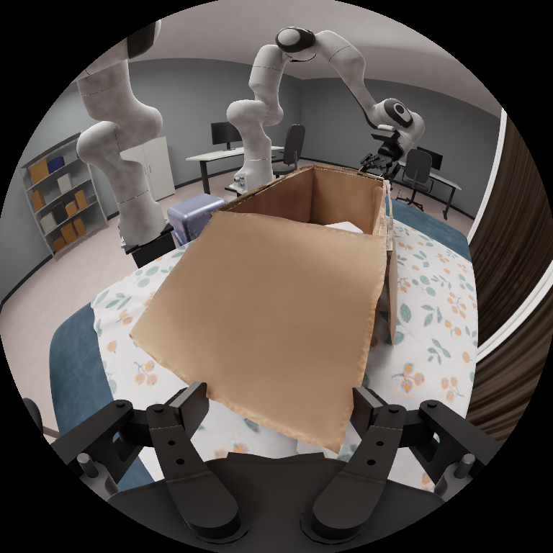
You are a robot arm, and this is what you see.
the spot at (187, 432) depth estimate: 7 centimetres.
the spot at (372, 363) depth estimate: 24 centimetres.
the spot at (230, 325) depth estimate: 13 centimetres.
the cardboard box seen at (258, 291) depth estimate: 14 centimetres.
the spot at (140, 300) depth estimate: 32 centimetres.
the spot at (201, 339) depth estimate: 12 centimetres.
